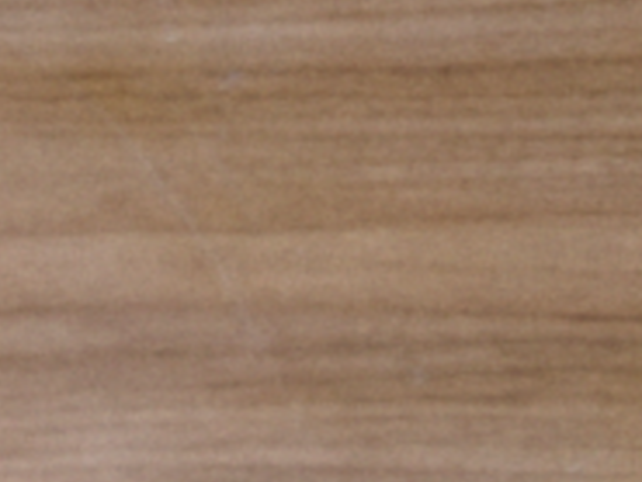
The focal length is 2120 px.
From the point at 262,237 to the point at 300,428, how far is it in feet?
0.133

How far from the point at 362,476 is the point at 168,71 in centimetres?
9.4

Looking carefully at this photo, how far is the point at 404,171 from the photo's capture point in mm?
420

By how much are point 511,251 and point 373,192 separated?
3.0cm

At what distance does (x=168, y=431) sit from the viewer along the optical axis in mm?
394

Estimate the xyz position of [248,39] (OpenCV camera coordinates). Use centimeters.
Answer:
(-1.5, -4.1, 43.2)

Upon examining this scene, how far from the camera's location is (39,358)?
1.309 feet

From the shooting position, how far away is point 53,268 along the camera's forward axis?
40.8 cm

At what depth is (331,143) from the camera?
42.2 centimetres

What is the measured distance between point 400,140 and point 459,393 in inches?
2.18

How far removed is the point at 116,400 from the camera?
39.6 centimetres

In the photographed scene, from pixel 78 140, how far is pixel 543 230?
0.094 m

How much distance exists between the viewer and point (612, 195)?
42.0 cm

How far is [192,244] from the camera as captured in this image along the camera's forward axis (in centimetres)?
41.1

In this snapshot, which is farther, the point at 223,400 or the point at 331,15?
the point at 331,15

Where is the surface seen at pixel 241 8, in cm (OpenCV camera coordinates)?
(-1.6, -4.8, 43.5)

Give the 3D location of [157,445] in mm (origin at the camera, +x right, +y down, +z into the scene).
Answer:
(-30, 38, 392)

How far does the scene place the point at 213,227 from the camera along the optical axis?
16.26 inches

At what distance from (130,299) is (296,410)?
0.039 metres
